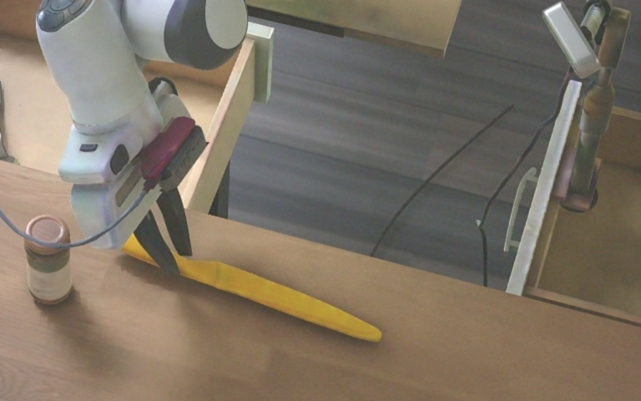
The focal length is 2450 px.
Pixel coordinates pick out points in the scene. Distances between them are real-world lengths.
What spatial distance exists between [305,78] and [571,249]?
3.878 ft

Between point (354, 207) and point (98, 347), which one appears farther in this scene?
point (354, 207)

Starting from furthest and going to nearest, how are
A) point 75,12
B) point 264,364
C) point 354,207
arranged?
point 354,207 → point 264,364 → point 75,12

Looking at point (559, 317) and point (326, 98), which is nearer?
point (559, 317)

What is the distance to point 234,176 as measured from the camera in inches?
157.65

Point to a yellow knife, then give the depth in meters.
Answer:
[275, 300], 2.696 meters

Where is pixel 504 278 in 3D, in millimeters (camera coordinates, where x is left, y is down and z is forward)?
(-294, 125, 3909)

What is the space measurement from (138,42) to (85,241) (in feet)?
0.712

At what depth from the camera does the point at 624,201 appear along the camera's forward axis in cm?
308.7

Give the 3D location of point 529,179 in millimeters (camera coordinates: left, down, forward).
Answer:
(-260, -26, 3044)

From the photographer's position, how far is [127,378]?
264.7 centimetres

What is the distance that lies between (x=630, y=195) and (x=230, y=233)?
0.591 metres

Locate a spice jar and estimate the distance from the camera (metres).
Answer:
(42, 267), 2.638 metres

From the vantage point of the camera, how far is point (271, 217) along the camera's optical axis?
3.958 metres

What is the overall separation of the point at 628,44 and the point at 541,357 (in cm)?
161.9

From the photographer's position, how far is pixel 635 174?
3115mm

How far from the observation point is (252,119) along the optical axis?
407.9cm

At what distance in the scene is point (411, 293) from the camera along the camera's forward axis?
2.734 meters

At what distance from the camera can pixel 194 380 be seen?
2.650 metres
